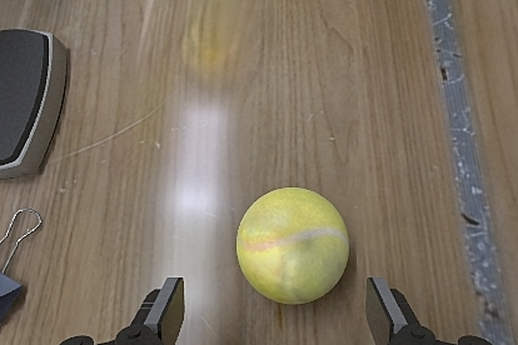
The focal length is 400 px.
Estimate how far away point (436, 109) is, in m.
0.304
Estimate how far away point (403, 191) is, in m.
0.283
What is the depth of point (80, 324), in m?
0.257
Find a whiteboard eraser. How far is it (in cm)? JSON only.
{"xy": [8, 84], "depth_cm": 28.8}
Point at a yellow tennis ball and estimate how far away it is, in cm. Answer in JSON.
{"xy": [307, 264], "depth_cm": 20.7}
